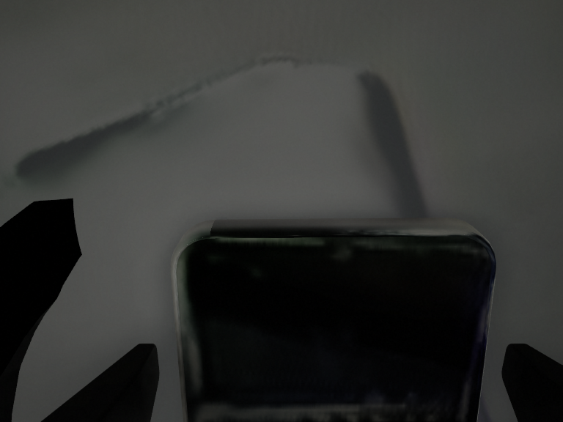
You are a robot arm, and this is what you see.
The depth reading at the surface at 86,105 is 11.8 cm.
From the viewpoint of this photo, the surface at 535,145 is 12.0 cm away.
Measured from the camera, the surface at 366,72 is 11.5 cm away.
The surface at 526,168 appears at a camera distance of 12.1 cm.
